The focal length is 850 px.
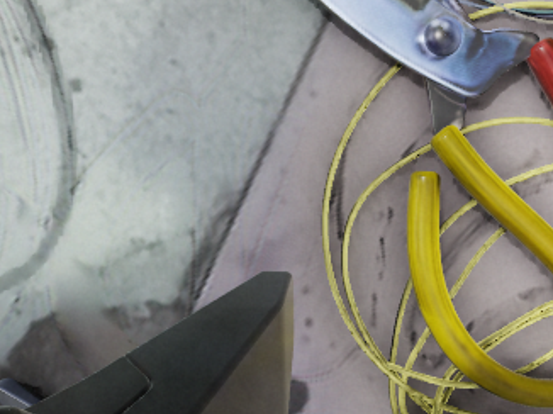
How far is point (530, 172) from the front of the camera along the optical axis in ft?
0.881

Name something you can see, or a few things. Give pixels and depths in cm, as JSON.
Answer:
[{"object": "snips", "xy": [436, 33], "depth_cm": 25.7}]

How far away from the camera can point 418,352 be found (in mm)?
270

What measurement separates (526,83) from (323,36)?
6.7cm

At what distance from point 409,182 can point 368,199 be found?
0.015 m

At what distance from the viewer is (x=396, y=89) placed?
271mm

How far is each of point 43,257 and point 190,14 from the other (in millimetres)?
88

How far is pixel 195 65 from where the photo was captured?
10.70 inches

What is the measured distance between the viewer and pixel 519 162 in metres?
0.273

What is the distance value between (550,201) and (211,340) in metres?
0.214

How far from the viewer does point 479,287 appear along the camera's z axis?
0.900 feet

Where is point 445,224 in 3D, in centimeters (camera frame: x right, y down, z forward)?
(5.4, 0.6, 26.9)

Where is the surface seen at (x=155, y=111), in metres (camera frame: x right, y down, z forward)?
(-0.037, -0.029, 0.273)

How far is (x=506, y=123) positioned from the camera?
0.271m

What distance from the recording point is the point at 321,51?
0.887ft
